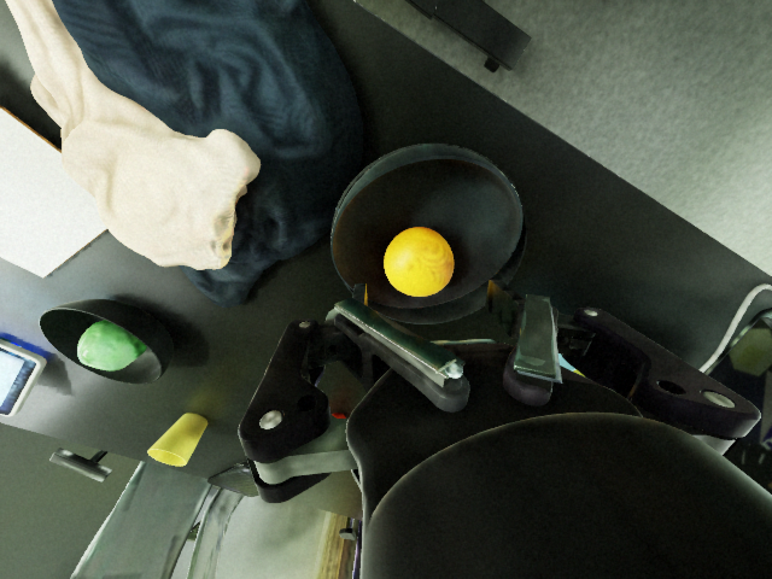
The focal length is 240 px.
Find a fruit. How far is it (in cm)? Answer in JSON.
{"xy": [430, 256], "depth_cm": 21.3}
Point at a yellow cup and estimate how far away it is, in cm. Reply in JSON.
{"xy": [176, 451], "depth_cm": 49.7}
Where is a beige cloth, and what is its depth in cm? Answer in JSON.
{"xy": [164, 210], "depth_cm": 17.8}
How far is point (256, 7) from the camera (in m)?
0.15
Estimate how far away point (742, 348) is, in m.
0.29
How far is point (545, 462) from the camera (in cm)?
3.3
